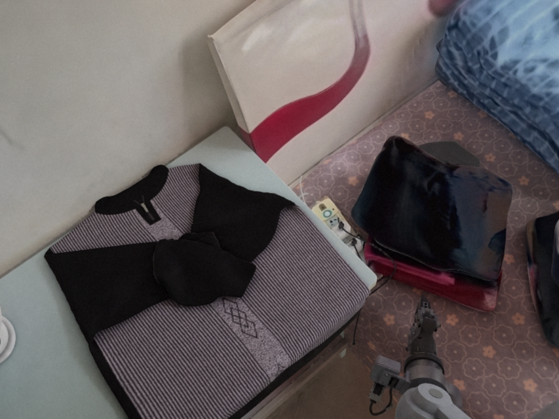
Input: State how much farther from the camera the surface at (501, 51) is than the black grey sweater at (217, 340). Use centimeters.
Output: 26.7
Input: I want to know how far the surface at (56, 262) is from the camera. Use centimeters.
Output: 107.0
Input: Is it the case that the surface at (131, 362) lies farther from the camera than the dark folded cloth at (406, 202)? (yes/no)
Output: no
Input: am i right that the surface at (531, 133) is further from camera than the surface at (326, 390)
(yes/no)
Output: no
